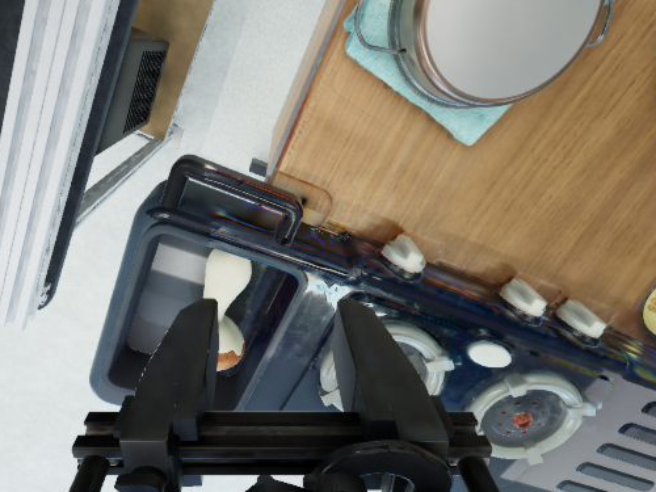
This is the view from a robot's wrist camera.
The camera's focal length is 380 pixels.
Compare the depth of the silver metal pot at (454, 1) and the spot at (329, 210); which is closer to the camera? silver metal pot at (454, 1)
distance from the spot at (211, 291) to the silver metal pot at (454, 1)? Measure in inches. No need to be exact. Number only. 8
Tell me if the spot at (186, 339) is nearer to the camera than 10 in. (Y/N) Y
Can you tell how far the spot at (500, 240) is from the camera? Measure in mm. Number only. 290
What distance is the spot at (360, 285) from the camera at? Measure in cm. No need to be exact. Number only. 24
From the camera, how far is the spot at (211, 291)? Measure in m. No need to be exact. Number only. 0.23
